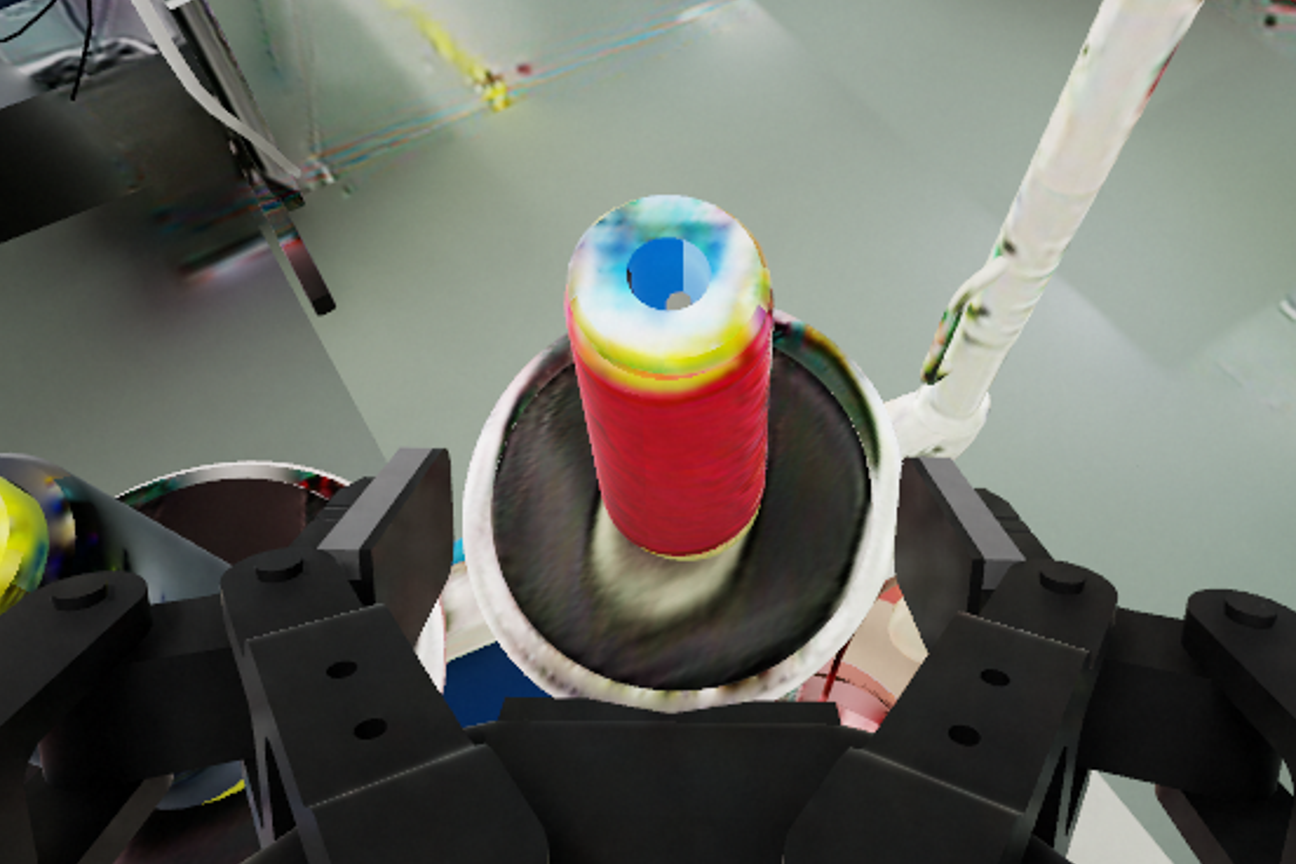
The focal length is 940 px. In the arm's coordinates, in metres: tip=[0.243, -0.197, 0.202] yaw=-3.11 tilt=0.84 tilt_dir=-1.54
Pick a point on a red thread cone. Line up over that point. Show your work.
Red thread cone: at (658, 442)
Going straight down, the gripper lands at: (674, 671)
Offset right in the image ≈ -0.004 m
Offset up in the image ≈ 0.027 m
Image right, in the arm's axes = (cos(yaw), sin(yaw)) = (cos(-3.11), sin(-3.11)) = (-1.000, -0.032)
Image up, in the arm's axes = (-sin(yaw), cos(yaw)) = (0.032, -1.000)
Move = offset right × image right + offset up × image up = -0.004 × (-1.000, -0.032) + 0.027 × (0.032, -1.000) = (0.005, -0.027) m
Target = tip + move = (0.243, -0.197) + (0.005, -0.027) = (0.248, -0.224) m
Length of the move = √(0.005² + (-0.027)²) = 0.027 m
Already lined up (within 0.02 m)? 0.027 ≥ 0.02, so no
